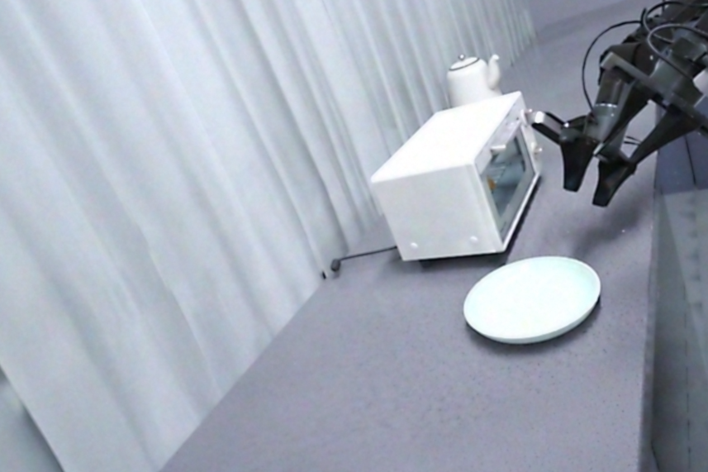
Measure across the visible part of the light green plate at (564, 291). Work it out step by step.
Actual size ≈ 19.4 cm
Edge pixels: (465, 317), (599, 283)
Size in pixels = √((599 − 465)² + (317 − 283)²) = 138 px
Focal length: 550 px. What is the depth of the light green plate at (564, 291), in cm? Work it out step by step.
Distance from the camera = focal length × actual size / size in pixels = 550 × 19.4 / 138 = 77.3 cm
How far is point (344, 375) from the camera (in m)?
0.832
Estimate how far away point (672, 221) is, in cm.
137.3
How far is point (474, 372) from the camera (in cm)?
73.0
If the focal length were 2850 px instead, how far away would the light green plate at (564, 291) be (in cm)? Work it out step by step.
Distance from the camera = focal length × actual size / size in pixels = 2850 × 19.4 / 138 = 400.7 cm
